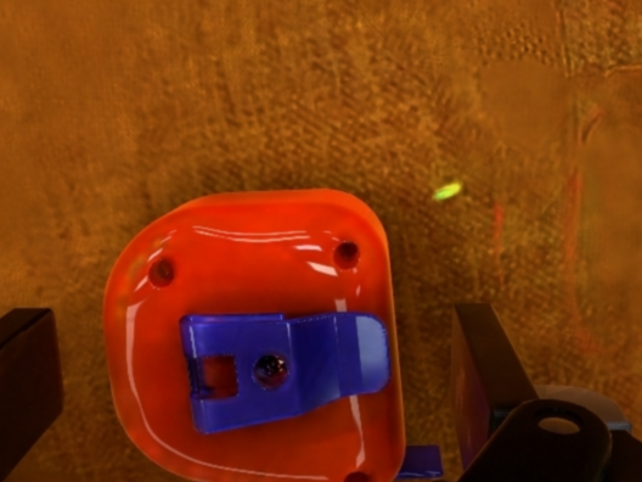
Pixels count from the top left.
Point [592, 110] lies ahead of the gripper tips, along the gripper axis, by 16 millimeters.
Before approaching point [592, 110], the arm must first move 68 millimeters right and 44 millimeters up.
Measured left/right from the fingertips, point [221, 149] sits 11 millimeters left.
Relative to the jaws, the side-to-side position of point [598, 237] is 71 millimeters right.
In the eye-in-hand camera, the up/down gap between the gripper's aim and point [221, 149] is 36 millimeters up.
The TCP, moving up or down in the tool frame to center on point [598, 237], needs to go 17 millimeters up.
